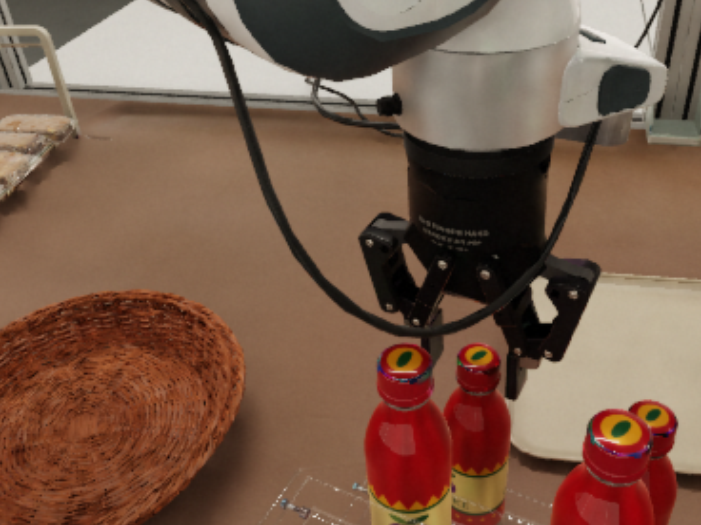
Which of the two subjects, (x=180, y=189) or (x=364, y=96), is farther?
(x=364, y=96)

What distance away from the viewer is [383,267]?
44.2 centimetres

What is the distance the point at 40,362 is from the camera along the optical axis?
29.56 inches

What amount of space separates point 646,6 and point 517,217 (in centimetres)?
145.5

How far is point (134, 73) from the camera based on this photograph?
145.1cm

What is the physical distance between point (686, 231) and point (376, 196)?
398 millimetres

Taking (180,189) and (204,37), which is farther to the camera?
(204,37)

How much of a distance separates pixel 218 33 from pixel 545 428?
1.645 ft

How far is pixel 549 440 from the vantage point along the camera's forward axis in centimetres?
64.0

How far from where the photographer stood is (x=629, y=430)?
1.037 ft

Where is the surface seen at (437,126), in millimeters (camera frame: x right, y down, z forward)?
(40, -62, 331)

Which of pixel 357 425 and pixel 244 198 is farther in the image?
pixel 244 198

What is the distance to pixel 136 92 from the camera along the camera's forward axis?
135.5 centimetres

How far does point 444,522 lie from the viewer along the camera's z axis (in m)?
0.419

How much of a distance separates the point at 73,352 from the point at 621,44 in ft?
2.013

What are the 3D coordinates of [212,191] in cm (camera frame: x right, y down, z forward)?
(-19.3, -10.0, 103.8)

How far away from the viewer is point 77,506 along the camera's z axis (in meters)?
0.612
